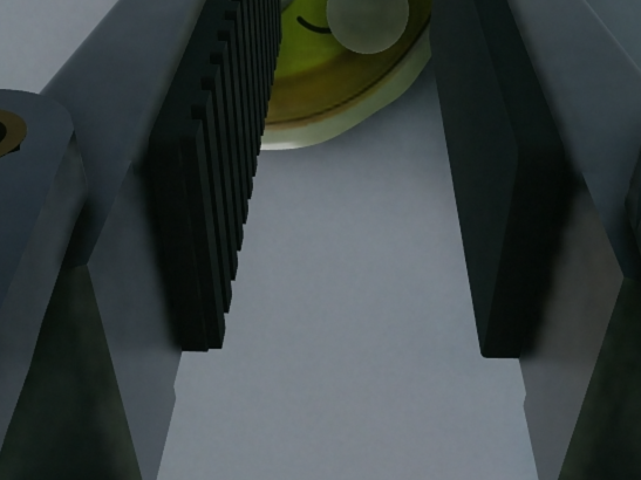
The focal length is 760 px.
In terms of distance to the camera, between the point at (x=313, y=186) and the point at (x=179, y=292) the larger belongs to the point at (x=313, y=186).
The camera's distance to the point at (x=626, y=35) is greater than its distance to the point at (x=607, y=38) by 6.6 cm.
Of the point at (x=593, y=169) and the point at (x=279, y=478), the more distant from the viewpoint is the point at (x=279, y=478).
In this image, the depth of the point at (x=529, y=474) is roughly 15.3 cm.
